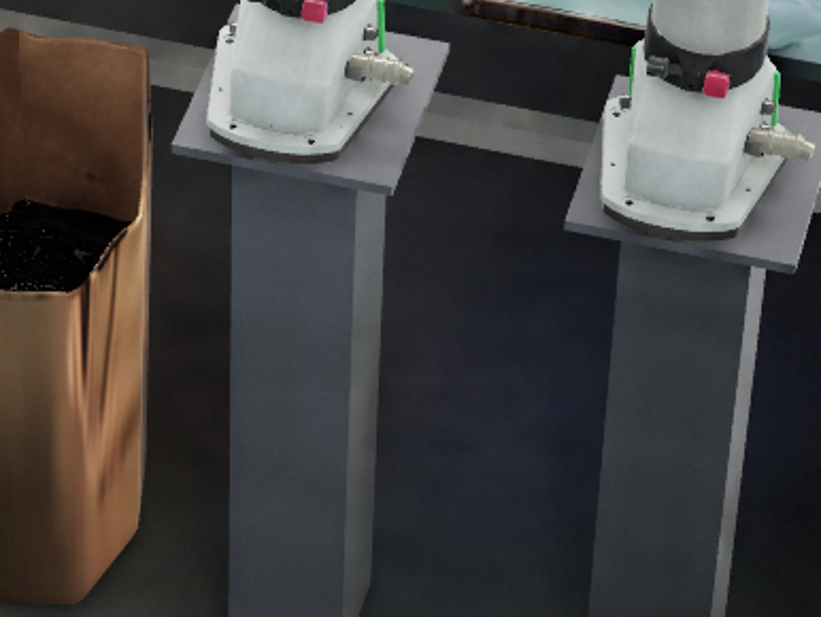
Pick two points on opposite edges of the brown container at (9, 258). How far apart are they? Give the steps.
Real size ~ 64.7 cm
Opposite edges: (1, 603), (12, 28)
Size in the image = sqrt((12 - 1)**2 + (603 - 28)**2) = 575 px
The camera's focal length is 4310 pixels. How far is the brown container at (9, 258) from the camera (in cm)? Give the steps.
Distance from the camera = focal length * real size / size in the image = 4310 * 64.7 / 575 = 485.0 cm
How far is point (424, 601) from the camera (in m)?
4.86
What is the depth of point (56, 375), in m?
4.60
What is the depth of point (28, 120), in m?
4.92
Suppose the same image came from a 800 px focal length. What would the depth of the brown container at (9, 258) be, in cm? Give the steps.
Distance from the camera = focal length * real size / size in the image = 800 * 64.7 / 575 = 90.0 cm
